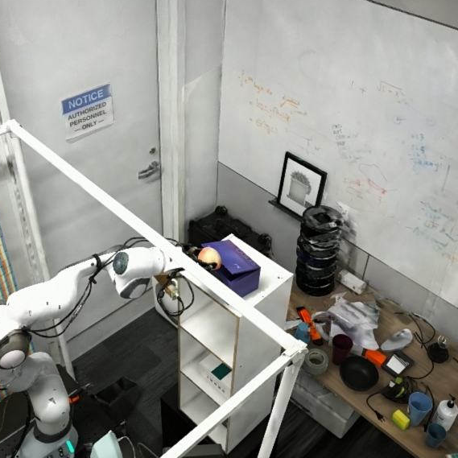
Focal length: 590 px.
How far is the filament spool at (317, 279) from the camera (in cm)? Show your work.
Actual size: about 17.9 cm
Endpoints: (296, 274), (331, 282)
Size in pixels = sqrt((331 - 296)^2 + (282 - 274)^2) = 36 px
Depth = focal length * actual size / size in pixels = 590 * 17.9 / 36 = 293.4 cm
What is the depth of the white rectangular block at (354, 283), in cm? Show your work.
Actual size: about 15.2 cm
Endpoints: (338, 273), (364, 290)
Size in pixels = sqrt((364 - 338)^2 + (290 - 273)^2) = 31 px
Depth = focal length * actual size / size in pixels = 590 * 15.2 / 31 = 289.3 cm
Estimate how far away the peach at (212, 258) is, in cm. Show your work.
Actual size: about 7.8 cm
Endpoints: (201, 250), (220, 264)
Size in pixels = sqrt((220 - 201)^2 + (264 - 250)^2) = 24 px
Depth = focal length * actual size / size in pixels = 590 * 7.8 / 24 = 191.8 cm
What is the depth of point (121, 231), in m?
3.47
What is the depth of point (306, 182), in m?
3.05
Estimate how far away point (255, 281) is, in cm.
206.6
